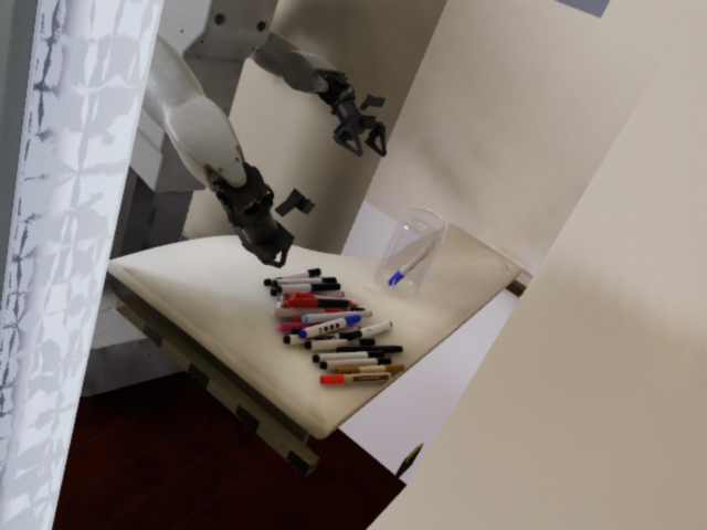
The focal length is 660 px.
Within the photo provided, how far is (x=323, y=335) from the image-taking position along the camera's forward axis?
3.731 feet

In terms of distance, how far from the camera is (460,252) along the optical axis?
1.667m

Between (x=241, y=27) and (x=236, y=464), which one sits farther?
(x=236, y=464)

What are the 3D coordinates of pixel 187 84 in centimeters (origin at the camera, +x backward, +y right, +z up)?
(-105.8, -26.8, 29.2)

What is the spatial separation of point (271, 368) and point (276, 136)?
120.6cm

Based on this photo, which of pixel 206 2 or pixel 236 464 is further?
pixel 236 464

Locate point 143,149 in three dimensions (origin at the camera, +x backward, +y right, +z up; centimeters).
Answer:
(-176.2, -56.6, 31.0)

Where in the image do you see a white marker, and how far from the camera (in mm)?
(358, 354), 1128 mm

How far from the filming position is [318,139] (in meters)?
2.010

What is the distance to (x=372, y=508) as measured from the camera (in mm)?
2022

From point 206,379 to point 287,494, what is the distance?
1.029 m

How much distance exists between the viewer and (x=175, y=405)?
2.078 m

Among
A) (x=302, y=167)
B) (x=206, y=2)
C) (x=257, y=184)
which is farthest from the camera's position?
(x=302, y=167)

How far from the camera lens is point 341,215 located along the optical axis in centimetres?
203.3

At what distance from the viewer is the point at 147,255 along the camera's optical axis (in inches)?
46.17

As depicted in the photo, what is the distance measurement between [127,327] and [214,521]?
1.982ft

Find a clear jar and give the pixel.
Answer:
(428, 233)

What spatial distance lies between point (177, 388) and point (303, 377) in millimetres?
1220

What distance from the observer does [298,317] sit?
45.54 inches
